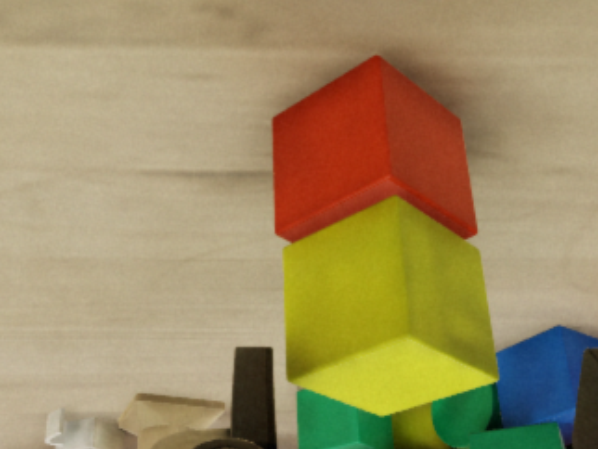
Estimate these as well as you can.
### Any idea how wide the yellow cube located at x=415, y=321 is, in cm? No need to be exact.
about 4cm

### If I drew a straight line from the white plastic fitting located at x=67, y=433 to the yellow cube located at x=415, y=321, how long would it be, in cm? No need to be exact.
about 24cm

